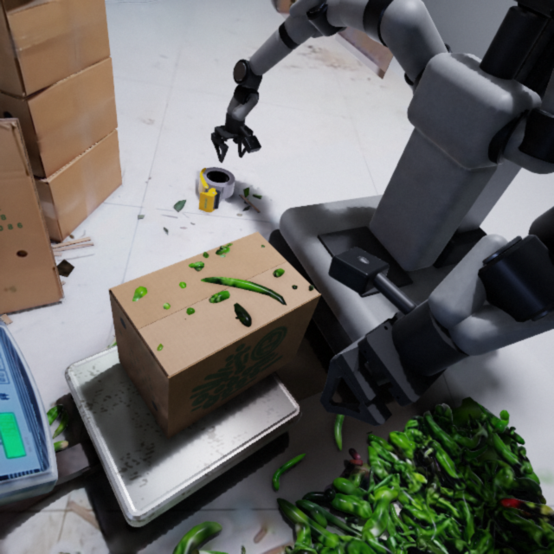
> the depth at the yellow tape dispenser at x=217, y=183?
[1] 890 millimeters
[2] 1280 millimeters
2
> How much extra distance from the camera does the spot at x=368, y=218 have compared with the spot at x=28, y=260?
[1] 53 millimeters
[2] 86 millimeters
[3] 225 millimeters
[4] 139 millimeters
3
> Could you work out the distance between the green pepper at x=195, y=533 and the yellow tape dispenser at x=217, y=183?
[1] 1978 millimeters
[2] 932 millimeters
2
